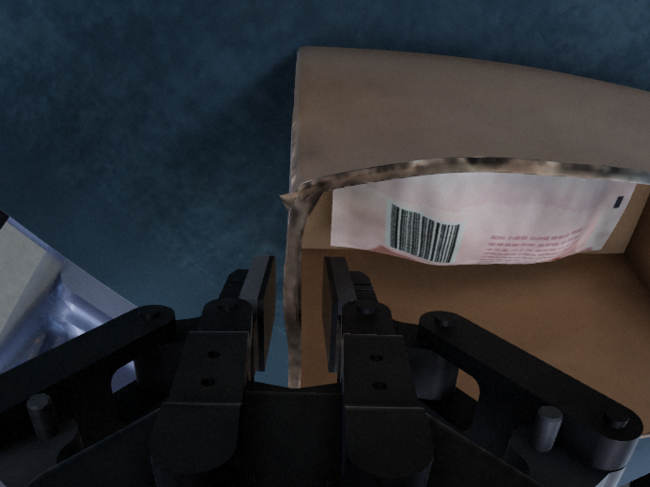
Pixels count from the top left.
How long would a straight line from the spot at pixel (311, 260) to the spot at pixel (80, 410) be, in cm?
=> 20.4 centimeters
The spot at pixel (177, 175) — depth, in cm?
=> 26.4 centimeters
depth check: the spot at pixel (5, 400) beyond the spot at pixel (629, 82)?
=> No
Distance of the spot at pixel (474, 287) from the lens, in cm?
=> 26.8 centimeters
